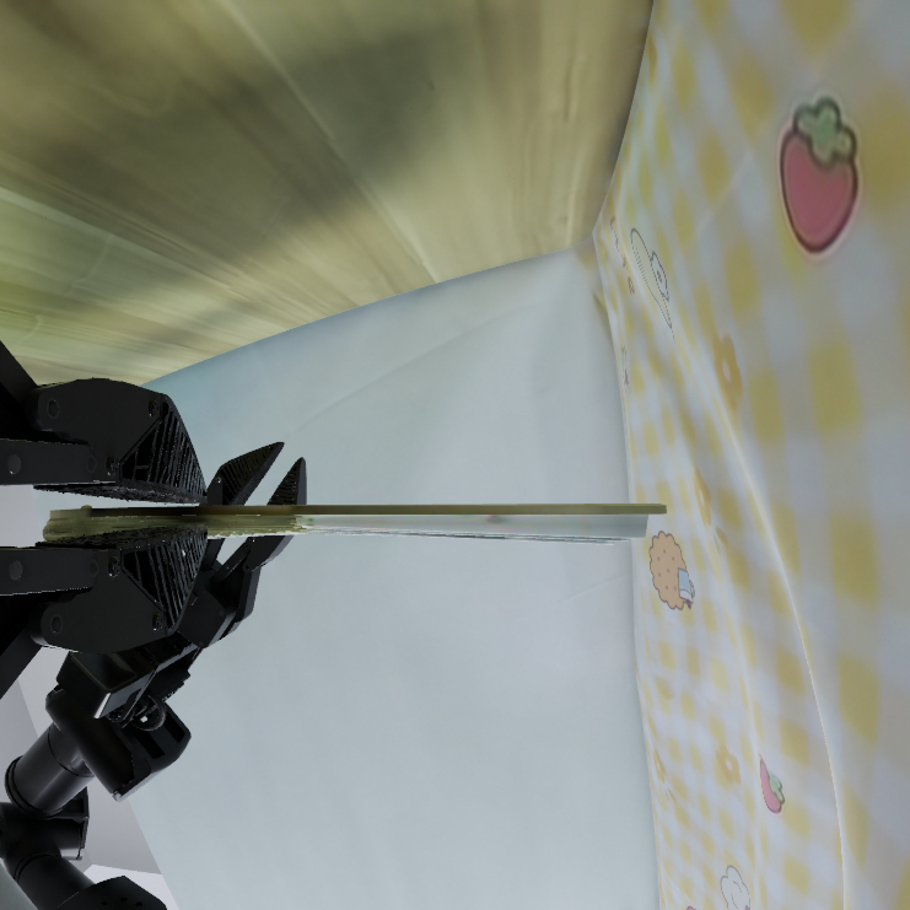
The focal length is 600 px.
Input: the move, not forward, that aims the claw at pixel (760, 613)? In cm, please.
Output: The planar move that aligns the end effector with pixel (760, 613) is 24.9 centimeters to the right and 5.5 centimeters down.
Input: By how much, and which way, is pixel (580, 31) off to the side of the gripper? In cm, please.
Output: Seen from the wrist camera, pixel (580, 31) is offset from the fingertips by 14.8 centimeters to the right.
Input: how far do I still have to push forward to be even with pixel (760, 613)
In cm, please.
Output: Ignoring sideways offset, pixel (760, 613) is ahead of the fingertips along the gripper's pointing direction by 10.4 centimeters.
Input: Need the left-right offset of pixel (777, 531) wrt the fingertips. In cm, please.
Output: The sideways correction needed to align the end effector with pixel (777, 531) is 20.3 centimeters to the right.
